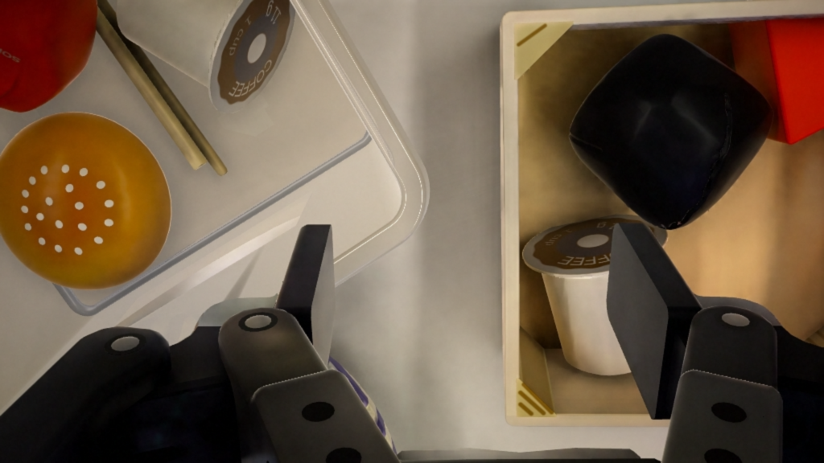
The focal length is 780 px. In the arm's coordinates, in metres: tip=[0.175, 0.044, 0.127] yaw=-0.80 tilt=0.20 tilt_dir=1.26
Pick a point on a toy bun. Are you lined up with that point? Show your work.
Toy bun: pixel (77, 174)
Spot straight below the gripper: (479, 166)
Offset right in the picture: about -0.148 m
Offset up in the picture: about -0.001 m
Picture right, in the arm's axes = (cos(yaw), sin(yaw)) = (cos(-0.80), sin(-0.80)) = (0.697, -0.717)
Picture up, in the arm's axes = (-sin(yaw), cos(yaw)) = (0.717, 0.697)
Move = offset right * picture right + offset up * picture up = -0.148 * (0.697, -0.717) + (-0.001) * (0.717, 0.697) = (-0.104, 0.105) m
New position = tip + move = (0.175, 0.044) + (-0.104, 0.105) = (0.071, 0.149) m
Length of the move = sqrt((-0.104)^2 + 0.105^2) = 0.148 m
Lined up (within 0.02 m)? 0.148 >= 0.02, so no
